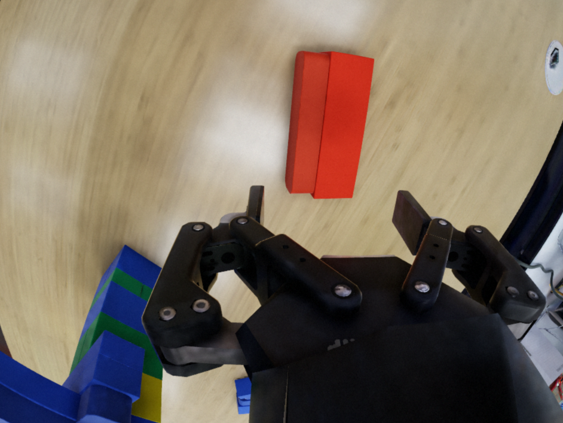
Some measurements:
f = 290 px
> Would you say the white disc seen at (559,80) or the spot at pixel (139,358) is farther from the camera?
the white disc seen at (559,80)
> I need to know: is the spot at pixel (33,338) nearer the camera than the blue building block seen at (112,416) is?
no
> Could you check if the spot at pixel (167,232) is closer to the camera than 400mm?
yes
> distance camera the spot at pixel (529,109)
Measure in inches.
11.6in
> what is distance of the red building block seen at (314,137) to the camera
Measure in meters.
0.229m
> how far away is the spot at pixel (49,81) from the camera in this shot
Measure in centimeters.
17.8cm
